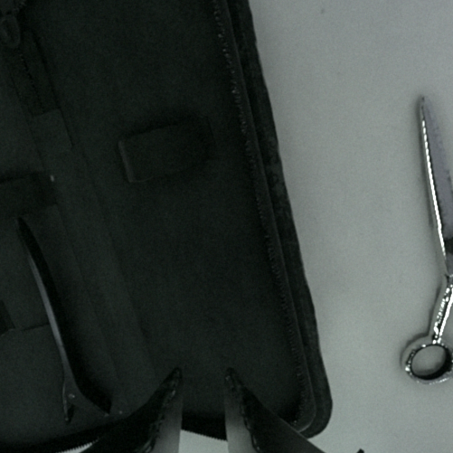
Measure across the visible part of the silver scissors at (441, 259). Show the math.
Physical size ≈ 12.9 cm
Endpoints: (441, 138), (441, 381)
Apparent size = 381 − 138 = 243 px
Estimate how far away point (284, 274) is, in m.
0.137
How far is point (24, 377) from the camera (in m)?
0.196
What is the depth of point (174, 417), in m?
0.113
